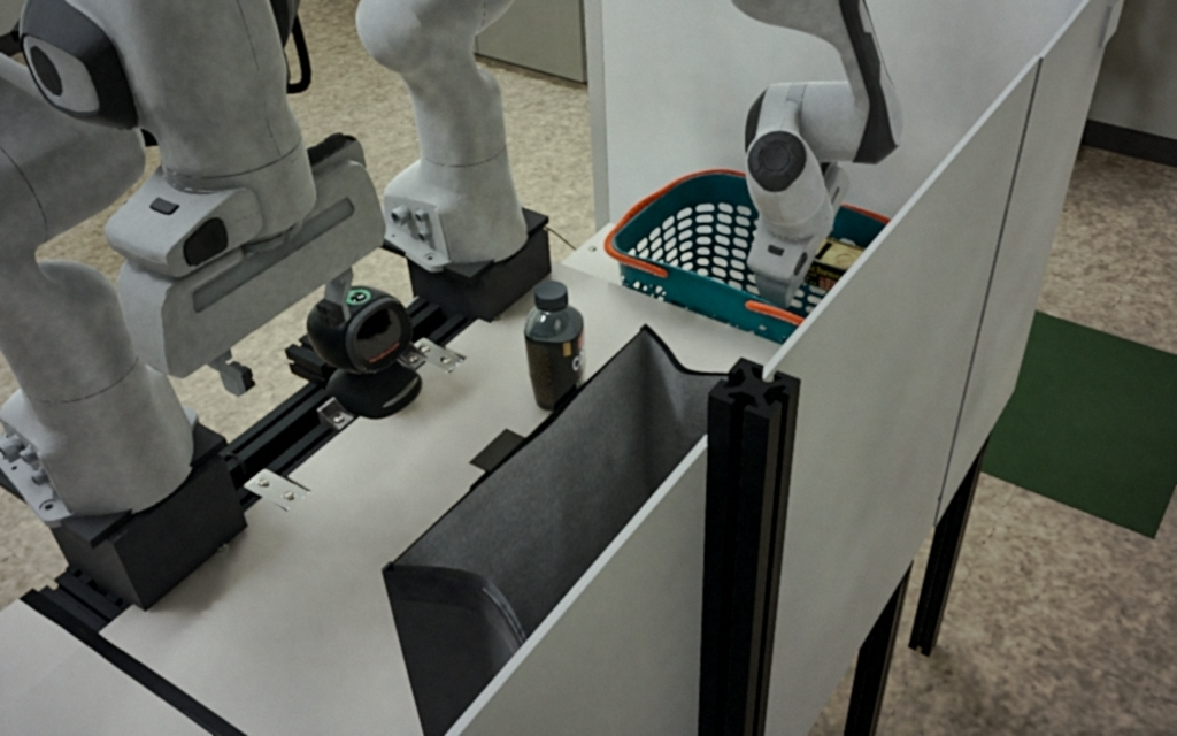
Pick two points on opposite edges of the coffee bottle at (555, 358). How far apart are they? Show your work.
Real size ~ 7.1 cm
Endpoints: (526, 361), (586, 355)
Size in pixels = sqrt((586 - 526)**2 + (361 - 355)**2) = 60 px
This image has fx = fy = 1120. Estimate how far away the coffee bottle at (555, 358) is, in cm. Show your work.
Depth = focal length * real size / size in pixels = 1120 * 7.1 / 60 = 132.5 cm
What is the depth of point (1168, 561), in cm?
214.9
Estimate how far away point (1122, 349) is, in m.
2.625
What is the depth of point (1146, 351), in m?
2.615
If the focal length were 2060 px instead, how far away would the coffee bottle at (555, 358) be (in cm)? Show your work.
Depth = focal length * real size / size in pixels = 2060 * 7.1 / 60 = 243.8 cm
